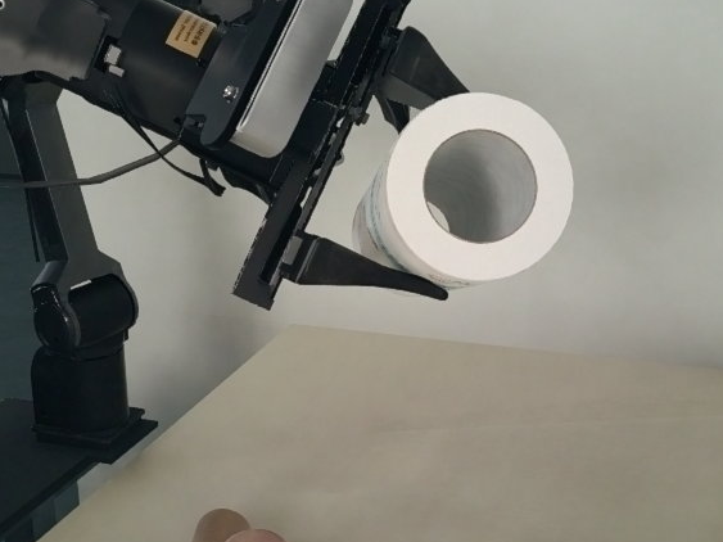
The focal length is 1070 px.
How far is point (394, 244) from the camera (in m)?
0.474
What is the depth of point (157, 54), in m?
0.465
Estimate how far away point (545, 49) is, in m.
1.334
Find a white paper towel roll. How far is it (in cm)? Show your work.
Location: (443, 150)
Opposite edges: (429, 279), (518, 101)
Span in the image = sqrt((518 - 429)^2 + (279 - 101)^2) = 199 px
Physical span: about 8.5 cm
Distance from the camera = focal length * physical span / span in the image = 1070 * 8.5 / 199 = 45.7 cm
